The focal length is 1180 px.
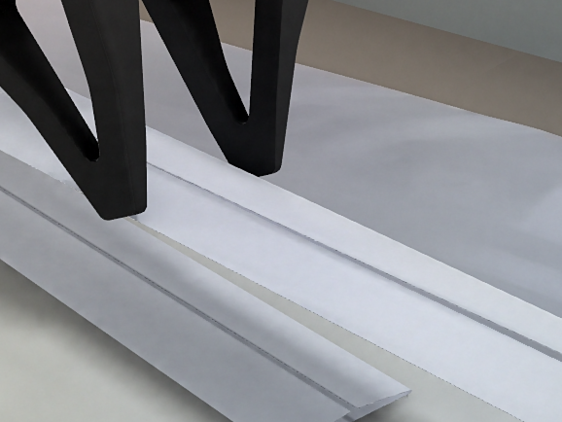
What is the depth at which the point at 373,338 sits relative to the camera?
0.241 m

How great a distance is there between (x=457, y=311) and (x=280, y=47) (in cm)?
8.6

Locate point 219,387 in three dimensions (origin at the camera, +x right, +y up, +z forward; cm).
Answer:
(-1.5, -4.3, 29.1)

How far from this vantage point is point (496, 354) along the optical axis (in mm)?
238

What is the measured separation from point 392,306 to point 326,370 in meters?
0.057

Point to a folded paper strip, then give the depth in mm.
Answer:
[415, 319], 248 mm

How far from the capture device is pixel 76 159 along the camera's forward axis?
282mm

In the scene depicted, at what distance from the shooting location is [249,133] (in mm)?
314

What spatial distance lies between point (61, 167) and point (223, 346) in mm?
62

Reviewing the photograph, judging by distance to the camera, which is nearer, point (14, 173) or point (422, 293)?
point (422, 293)

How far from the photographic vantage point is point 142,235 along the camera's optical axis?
36.3 centimetres

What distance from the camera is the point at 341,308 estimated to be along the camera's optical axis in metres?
0.250

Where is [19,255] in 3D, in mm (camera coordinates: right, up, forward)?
(-75, -13, 339)

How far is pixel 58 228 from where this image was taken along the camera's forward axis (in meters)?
0.355

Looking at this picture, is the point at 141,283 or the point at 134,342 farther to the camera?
the point at 141,283

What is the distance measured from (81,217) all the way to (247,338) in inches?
3.25

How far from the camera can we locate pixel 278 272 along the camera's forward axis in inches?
10.31
